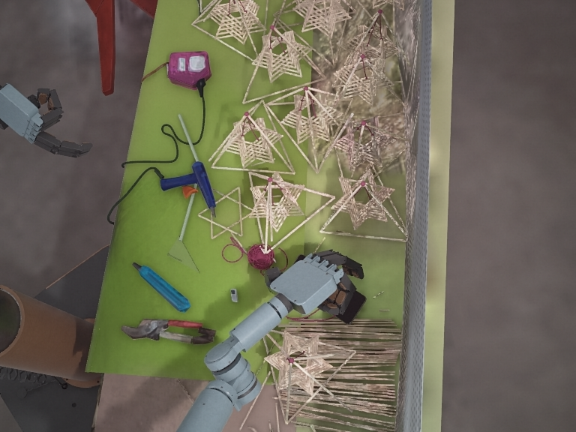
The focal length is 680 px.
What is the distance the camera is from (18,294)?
1392 millimetres

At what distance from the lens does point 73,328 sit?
1.616 meters

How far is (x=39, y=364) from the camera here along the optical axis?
4.952 ft

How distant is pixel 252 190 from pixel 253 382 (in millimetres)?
418

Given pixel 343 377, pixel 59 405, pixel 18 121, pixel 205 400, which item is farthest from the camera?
pixel 59 405

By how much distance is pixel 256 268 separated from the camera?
145.4 centimetres

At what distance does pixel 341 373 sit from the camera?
4.560 ft

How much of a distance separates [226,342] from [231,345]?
2.4 centimetres

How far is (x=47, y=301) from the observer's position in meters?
1.971

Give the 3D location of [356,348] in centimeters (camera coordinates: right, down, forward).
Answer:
(14.1, 27.2, 140.0)

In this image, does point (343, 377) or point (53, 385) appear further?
point (53, 385)

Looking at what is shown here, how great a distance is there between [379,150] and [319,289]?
1.199 ft

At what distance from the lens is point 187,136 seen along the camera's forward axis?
156.2 cm

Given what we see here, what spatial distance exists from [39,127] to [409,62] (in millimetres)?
830

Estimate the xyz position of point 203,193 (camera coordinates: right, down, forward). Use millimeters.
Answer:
(-186, -49, 1503)

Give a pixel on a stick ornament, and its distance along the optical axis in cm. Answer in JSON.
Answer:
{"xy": [263, 52], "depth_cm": 148.1}

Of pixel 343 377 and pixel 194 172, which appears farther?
pixel 194 172

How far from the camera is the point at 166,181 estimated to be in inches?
59.85
